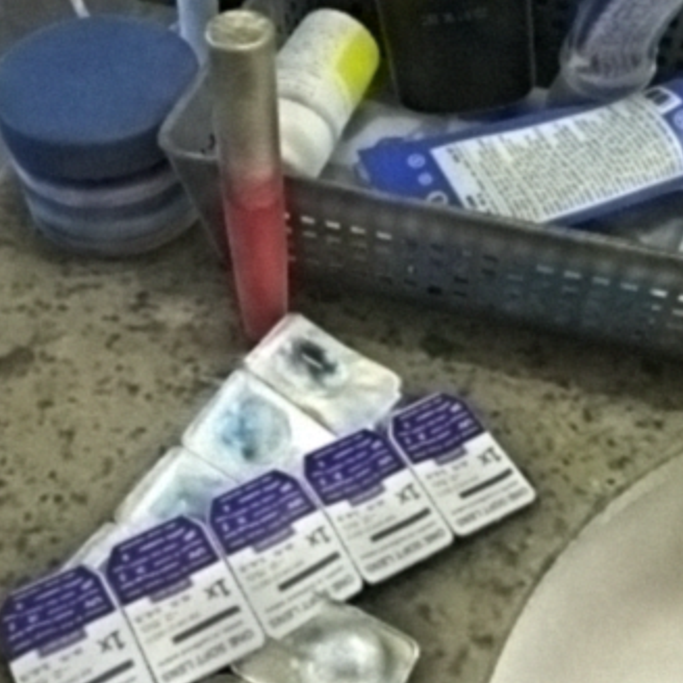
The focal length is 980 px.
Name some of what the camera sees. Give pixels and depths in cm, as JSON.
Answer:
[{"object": "small red bottle", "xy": [267, 298], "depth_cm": 30.3}]

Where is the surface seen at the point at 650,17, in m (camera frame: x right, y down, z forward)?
(0.107, -0.111, 0.337)

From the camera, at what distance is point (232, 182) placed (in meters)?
0.266

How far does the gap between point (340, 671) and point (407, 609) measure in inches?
1.23

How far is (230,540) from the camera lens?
0.265 meters

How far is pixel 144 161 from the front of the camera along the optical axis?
0.317 meters

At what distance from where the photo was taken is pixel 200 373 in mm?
316

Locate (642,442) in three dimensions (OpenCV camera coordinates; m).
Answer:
(0.092, 0.031, 0.298)

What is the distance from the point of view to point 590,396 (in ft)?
1.013

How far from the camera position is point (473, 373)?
1.033ft

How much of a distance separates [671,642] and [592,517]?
0.456 feet

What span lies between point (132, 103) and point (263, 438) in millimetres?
118

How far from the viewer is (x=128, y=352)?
321mm

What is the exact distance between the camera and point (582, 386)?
311 mm

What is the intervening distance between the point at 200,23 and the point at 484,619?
0.236 meters
